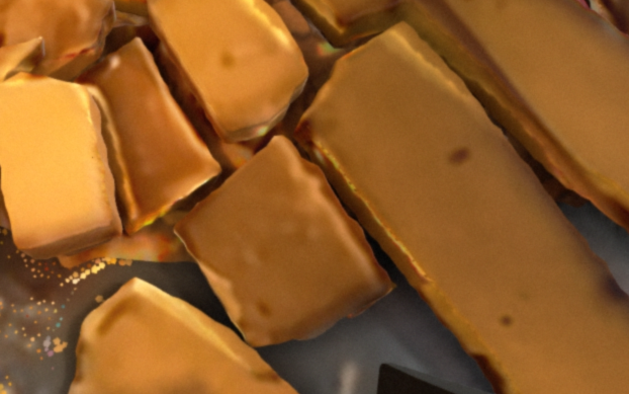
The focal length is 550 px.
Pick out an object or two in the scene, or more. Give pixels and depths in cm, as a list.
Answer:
- small golden-brown block [269,74]: 16.4 cm
- orange-brown square slab [327,267]: 15.2 cm

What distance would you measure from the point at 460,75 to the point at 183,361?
124 mm

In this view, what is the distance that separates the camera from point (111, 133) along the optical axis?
16.7 cm

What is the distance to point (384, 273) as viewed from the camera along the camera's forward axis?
5.87 inches

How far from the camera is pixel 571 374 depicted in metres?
0.17

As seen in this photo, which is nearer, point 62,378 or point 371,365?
point 62,378

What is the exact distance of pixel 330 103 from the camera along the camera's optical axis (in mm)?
170

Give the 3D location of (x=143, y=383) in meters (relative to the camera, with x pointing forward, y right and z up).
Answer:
(0.152, -0.050, -0.054)

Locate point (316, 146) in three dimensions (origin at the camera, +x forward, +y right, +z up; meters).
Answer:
(0.170, -0.001, 0.015)

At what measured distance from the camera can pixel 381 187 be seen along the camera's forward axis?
16.8 cm

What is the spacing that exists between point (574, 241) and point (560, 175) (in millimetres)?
25

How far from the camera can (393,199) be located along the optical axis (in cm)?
16.8

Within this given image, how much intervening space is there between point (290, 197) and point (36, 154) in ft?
0.23

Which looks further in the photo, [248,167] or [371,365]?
[371,365]

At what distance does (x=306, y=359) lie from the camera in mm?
172

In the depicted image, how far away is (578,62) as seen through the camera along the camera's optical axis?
0.19 metres
